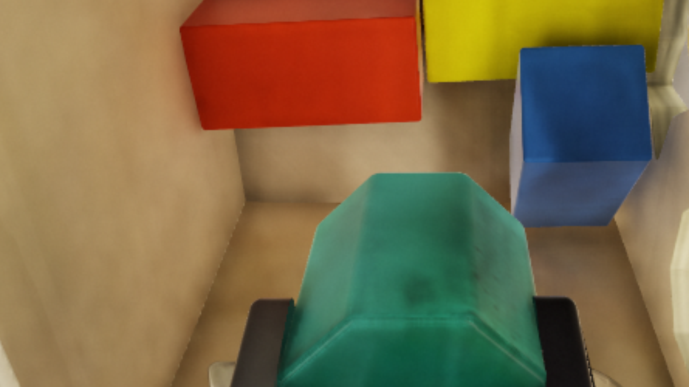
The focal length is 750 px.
> How far are the gripper fingertips from the red bar at (233, 47), in m? Tell me briefly.
Approximately 0.102 metres.
> Give the lateral move that would center the gripper on the blue bar at (601, 87). (Unit: m) Tell me briefly.
Something like 0.042 metres to the right.
> How far forward, along the gripper's axis, is the blue bar at (601, 87) from the tips of the jaws, in m? Tell me briefly.
0.072 metres along the approach axis.
